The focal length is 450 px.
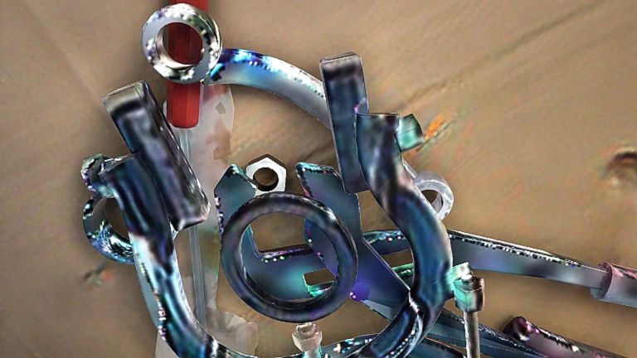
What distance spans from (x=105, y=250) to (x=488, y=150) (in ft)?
0.47

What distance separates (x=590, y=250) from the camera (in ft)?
0.61

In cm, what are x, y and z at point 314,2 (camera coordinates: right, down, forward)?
(-0.1, -5.8, 14.9)

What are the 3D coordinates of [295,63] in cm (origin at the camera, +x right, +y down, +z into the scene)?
(-0.8, -4.0, 15.5)

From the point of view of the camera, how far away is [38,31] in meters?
0.15

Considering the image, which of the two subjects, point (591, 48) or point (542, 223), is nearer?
point (591, 48)

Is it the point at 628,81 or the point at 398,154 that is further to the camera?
the point at 628,81

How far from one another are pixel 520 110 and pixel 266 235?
4.14 inches

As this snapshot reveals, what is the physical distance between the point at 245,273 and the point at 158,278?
2.8cm

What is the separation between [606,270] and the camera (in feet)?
0.55

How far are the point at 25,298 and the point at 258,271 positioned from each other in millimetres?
94

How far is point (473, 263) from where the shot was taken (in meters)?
0.16

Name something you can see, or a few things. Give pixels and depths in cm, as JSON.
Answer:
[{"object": "black ring", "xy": [263, 203], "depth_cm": 14.4}, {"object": "hex nut", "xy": [278, 164], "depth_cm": 15.9}, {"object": "dark curved clamp", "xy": [375, 165], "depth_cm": 13.8}]

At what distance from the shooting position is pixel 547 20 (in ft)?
0.51

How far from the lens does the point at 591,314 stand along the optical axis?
0.639ft

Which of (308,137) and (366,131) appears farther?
(308,137)

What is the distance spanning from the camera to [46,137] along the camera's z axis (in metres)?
0.16

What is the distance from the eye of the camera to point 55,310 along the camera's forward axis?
17.8 centimetres
